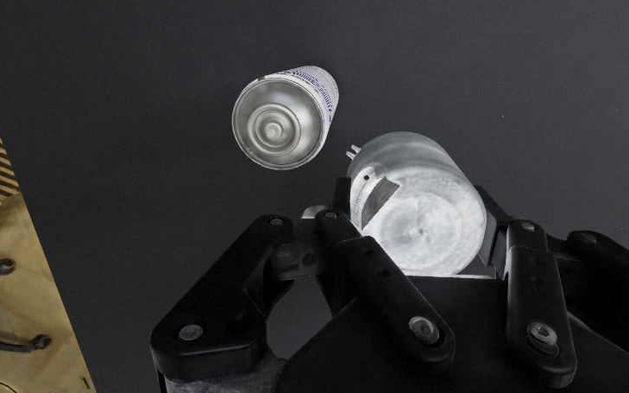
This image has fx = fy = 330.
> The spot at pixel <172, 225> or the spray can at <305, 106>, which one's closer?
spray can at <305, 106>
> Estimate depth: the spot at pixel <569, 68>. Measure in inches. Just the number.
12
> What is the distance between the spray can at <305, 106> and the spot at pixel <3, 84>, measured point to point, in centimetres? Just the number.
40
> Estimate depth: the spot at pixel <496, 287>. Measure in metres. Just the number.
0.09
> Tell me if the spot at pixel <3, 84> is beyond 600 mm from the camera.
Nope.
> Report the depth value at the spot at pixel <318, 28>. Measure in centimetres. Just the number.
33
